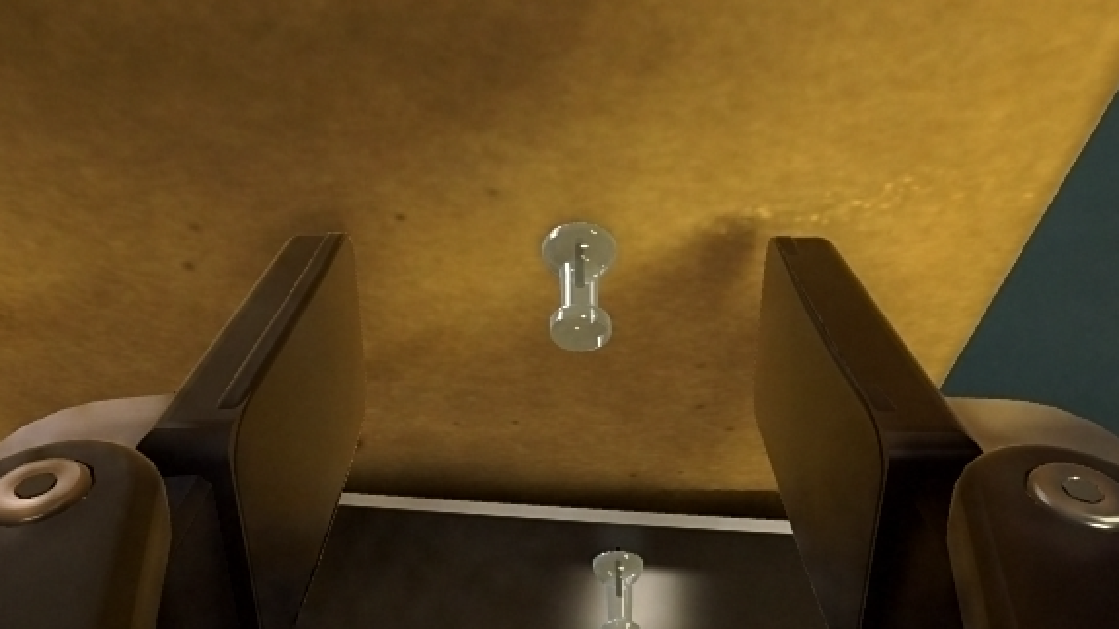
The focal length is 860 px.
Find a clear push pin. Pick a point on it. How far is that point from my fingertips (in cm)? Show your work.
Where the fingertips would meet: pixel (560, 313), depth ≈ 9.5 cm
Clear push pin: pixel (574, 254), depth ≈ 9.9 cm
Forward = object depth - fingertip depth = 9.9 - 9.5 = 0.4 cm
Right of the fingertips ≈ 0.2 cm
Down from the fingertips ≈ -0.6 cm
Total distance = √(forward² + right² + down²) = √(0.4² + 0.2² + (-0.6)²) = 0.7 cm
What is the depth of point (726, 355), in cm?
12.2
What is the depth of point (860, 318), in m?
0.07
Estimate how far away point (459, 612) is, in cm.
18.7
